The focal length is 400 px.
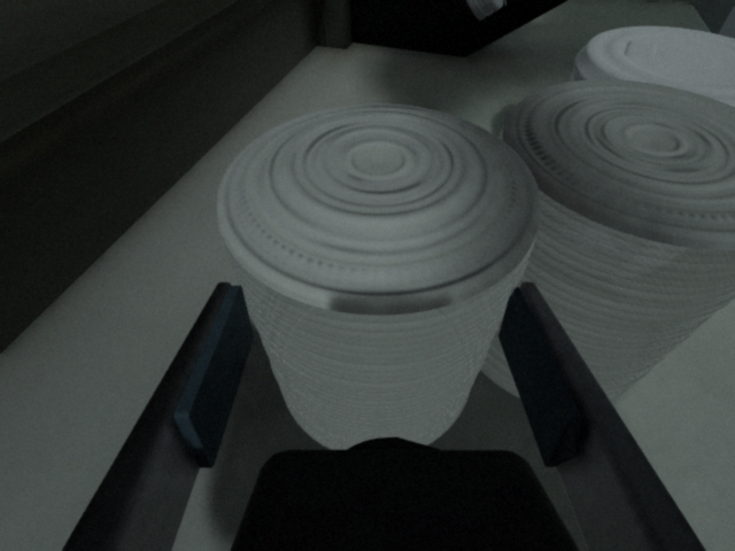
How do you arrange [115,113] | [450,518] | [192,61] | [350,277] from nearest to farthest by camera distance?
[450,518], [350,277], [115,113], [192,61]

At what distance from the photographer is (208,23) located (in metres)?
0.30

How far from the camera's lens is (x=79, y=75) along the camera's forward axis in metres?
0.18

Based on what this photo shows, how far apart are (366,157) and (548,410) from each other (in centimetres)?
8.3

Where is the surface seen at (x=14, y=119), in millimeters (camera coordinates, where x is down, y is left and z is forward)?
(-63, 144, 162)

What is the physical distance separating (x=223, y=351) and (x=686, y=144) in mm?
159

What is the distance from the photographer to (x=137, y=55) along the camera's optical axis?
0.686 ft

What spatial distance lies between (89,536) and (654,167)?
6.48 inches

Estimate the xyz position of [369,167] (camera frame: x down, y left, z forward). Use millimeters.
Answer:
(-32, -1, 116)

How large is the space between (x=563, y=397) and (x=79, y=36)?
0.24 meters

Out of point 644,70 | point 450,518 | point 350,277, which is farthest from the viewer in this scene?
point 644,70

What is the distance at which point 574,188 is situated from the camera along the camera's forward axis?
118 millimetres

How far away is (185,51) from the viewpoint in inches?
11.38

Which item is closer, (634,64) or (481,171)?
(481,171)

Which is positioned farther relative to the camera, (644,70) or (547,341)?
(644,70)

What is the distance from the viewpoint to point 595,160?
0.13 metres

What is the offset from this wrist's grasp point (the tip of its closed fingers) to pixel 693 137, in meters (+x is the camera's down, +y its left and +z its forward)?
(-0.058, -0.109, 0.015)

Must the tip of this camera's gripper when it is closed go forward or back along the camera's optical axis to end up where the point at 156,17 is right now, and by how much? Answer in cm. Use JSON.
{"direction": "forward", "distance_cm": 9.5}

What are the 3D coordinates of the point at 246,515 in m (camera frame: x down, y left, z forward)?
(0.017, 0.009, 0.028)

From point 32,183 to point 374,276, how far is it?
218mm

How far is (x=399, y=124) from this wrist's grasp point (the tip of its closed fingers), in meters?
0.06

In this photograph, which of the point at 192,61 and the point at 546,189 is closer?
the point at 546,189

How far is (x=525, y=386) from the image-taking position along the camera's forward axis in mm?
104

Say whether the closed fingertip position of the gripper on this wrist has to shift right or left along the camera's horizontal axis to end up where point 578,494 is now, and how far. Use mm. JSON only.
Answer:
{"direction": "right", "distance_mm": 42}

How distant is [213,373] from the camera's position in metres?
0.09

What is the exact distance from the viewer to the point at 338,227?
0.324 feet

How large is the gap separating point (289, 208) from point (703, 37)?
242mm
